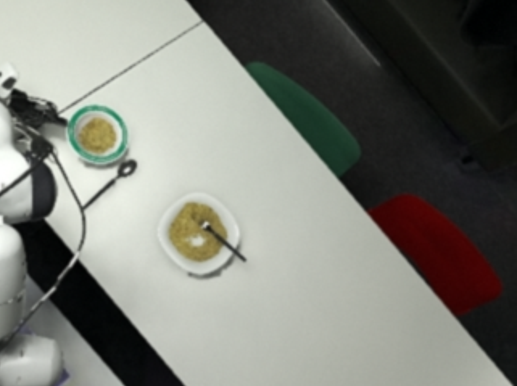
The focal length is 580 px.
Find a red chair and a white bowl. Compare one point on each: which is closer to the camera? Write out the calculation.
Red chair: at (475, 283), depth ≈ 192.4 cm
White bowl: at (79, 123), depth ≈ 155.0 cm
Depths: 155.0 < 192.4
Answer: white bowl
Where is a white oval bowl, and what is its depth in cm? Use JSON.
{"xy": [205, 269], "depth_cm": 155.7}
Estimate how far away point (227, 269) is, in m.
1.61
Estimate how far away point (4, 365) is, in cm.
99.0
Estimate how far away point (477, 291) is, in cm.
193.0
